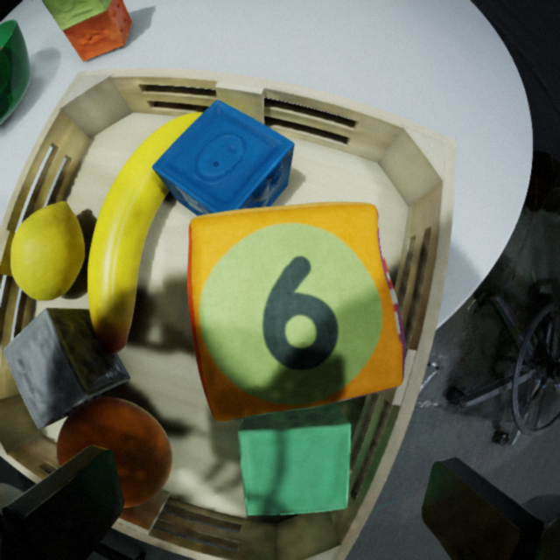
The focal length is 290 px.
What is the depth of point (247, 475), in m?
0.120
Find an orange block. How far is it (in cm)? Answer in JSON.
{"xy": [86, 38], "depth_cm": 17.4}
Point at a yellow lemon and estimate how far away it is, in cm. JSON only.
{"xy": [47, 232], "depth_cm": 13.2}
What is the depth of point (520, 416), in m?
0.662
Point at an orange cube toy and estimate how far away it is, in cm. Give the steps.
Location: (314, 341)
Edges: (190, 321), (394, 290)
Size in pixels = √((394 − 190)² + (321 − 290)²) = 206 px
Actual size ≈ 7.8 cm
Distance from the camera = focal length × actual size / size in pixels = 290 × 7.8 / 206 = 11.0 cm
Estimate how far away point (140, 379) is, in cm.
17.2
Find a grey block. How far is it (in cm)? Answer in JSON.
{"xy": [48, 385], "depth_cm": 12.0}
